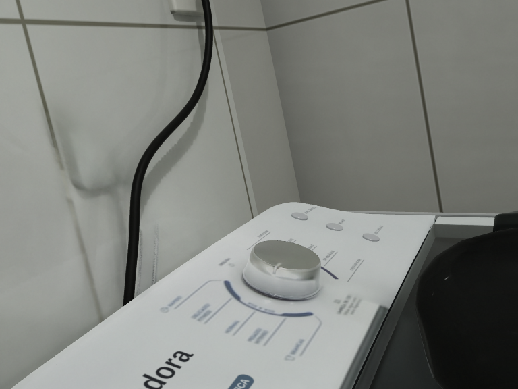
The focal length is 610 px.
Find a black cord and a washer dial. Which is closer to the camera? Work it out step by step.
Black cord: at (135, 207), depth ≈ 51.4 cm
Washer dial: at (268, 270), depth ≈ 44.3 cm
Compare the depths: 44.3 < 51.4
Closer to the camera: washer dial
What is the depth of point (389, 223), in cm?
65.1
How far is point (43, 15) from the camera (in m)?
0.479
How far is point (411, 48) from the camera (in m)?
0.818
